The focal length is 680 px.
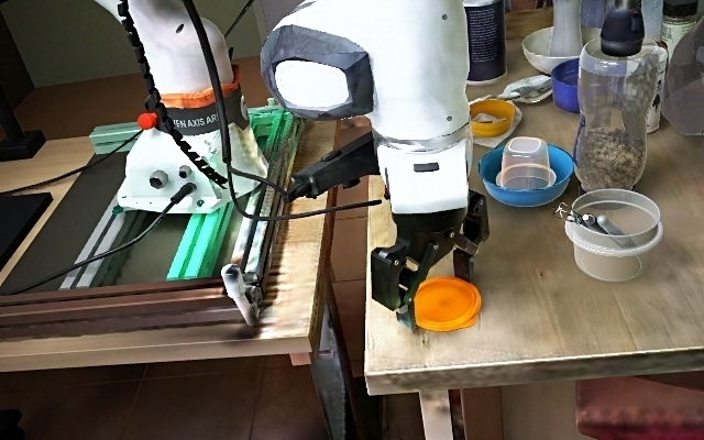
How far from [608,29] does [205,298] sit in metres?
0.538

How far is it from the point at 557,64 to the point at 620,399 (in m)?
0.565

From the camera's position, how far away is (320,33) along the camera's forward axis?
0.547 metres

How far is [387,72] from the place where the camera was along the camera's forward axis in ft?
1.772

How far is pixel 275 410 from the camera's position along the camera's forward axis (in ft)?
5.930

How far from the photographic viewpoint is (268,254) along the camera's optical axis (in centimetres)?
90.0

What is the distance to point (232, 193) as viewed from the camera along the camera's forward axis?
2.267ft

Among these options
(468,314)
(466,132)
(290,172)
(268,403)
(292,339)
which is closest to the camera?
(466,132)

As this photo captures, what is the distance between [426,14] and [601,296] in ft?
1.188

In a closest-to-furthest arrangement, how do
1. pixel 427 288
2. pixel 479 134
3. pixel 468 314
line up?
pixel 468 314, pixel 427 288, pixel 479 134

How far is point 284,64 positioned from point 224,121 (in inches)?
7.41

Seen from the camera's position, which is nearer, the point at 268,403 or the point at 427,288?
the point at 427,288

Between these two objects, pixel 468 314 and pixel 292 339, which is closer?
pixel 468 314

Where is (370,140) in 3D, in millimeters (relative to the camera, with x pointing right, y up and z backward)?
(18, 78, -670)

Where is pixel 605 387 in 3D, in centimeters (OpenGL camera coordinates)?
(27.0, -17.8, -72.4)

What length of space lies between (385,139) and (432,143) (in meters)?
0.042

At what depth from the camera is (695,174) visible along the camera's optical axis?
85.2 cm

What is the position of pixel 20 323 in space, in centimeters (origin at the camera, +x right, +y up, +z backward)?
(-41.8, -13.1, -85.9)

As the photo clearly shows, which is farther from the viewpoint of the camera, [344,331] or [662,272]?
[344,331]

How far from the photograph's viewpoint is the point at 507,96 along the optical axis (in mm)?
1059

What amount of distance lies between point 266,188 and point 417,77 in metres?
0.494

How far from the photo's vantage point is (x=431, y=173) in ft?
1.836

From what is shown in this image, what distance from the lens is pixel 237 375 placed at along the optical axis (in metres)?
1.934
